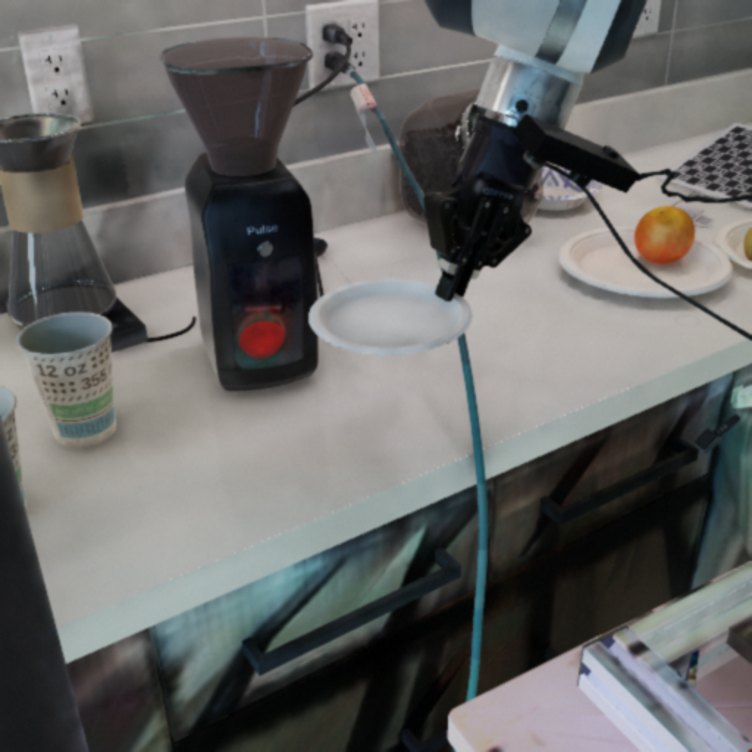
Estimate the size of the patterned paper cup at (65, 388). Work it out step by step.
Physical size ≈ 13.2 cm
Edges: (63, 312), (68, 446)
Size in the image = √((68 - 63)² + (446 - 312)²) = 134 px
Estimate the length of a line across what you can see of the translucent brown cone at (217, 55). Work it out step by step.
Physical size ≈ 14.5 cm
Edges: (160, 60), (311, 49)
Size in the image = √((311 - 160)² + (60 - 49)²) = 151 px
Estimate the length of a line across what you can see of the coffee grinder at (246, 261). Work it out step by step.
Physical size ≈ 32.1 cm
Edges: (236, 73), (253, 390)
Size in the image = √((253 - 236)² + (390 - 73)²) = 317 px
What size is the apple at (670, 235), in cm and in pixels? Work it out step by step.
Physical size ≈ 7.6 cm
Edges: (634, 235), (694, 235)
Size in the image = 694 - 634 = 60 px
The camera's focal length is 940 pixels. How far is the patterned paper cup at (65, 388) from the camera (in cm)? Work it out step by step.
Depth = focal length × physical size / size in the image = 940 × 13.2 / 134 = 92.6 cm
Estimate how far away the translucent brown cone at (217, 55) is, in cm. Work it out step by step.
Depth = focal length × physical size / size in the image = 940 × 14.5 / 151 = 90.3 cm
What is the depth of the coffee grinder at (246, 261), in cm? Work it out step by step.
Depth = focal length × physical size / size in the image = 940 × 32.1 / 317 = 95.2 cm
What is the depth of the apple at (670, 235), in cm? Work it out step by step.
Depth = focal length × physical size / size in the image = 940 × 7.6 / 60 = 119.1 cm
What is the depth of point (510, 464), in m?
0.95
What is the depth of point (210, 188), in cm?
92.6
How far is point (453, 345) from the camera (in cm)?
109.7
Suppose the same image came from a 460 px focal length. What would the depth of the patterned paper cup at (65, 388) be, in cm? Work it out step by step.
Depth = focal length × physical size / size in the image = 460 × 13.2 / 134 = 45.3 cm
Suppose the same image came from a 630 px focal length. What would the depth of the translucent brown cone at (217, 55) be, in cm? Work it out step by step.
Depth = focal length × physical size / size in the image = 630 × 14.5 / 151 = 60.5 cm
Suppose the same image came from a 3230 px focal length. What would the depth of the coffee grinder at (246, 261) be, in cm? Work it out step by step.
Depth = focal length × physical size / size in the image = 3230 × 32.1 / 317 = 327.1 cm
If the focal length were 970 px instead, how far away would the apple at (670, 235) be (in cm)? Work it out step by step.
Depth = focal length × physical size / size in the image = 970 × 7.6 / 60 = 122.9 cm
